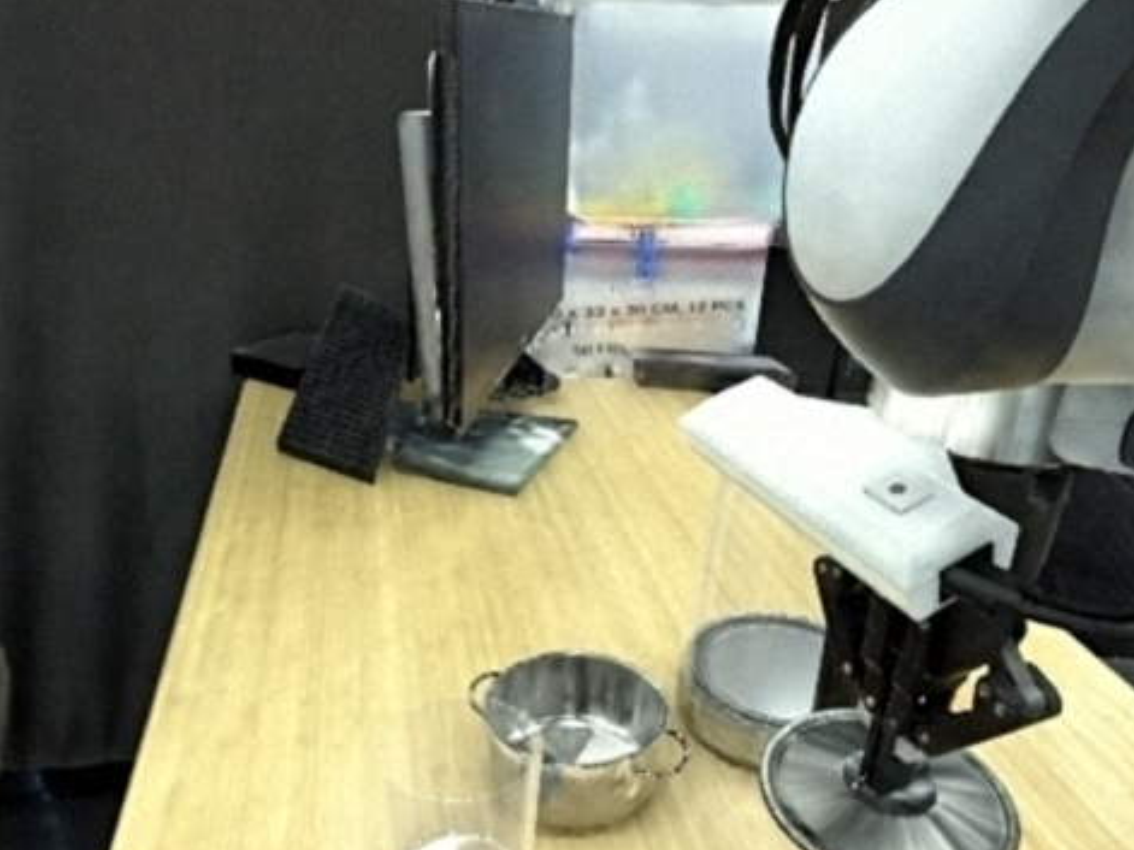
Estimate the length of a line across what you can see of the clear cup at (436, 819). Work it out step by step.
Actual span ≈ 7.8 cm
Endpoints: (381, 819), (534, 819)
Apparent span = 534 - 381 = 153 px
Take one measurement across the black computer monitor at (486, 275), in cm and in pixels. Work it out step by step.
Actual span ≈ 47.7 cm
Endpoints: (479, 491), (497, 2)
Apparent span = √((497 - 479)² + (491 - 2)²) = 489 px
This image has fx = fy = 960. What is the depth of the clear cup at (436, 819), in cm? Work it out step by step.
Distance = focal length × actual span / apparent span = 960 × 7.8 / 153 = 48.9 cm
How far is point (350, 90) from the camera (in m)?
1.26
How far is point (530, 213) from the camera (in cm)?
105.0
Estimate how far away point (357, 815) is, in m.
0.59
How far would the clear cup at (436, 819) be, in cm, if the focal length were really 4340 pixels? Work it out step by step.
Distance = focal length × actual span / apparent span = 4340 × 7.8 / 153 = 221.3 cm
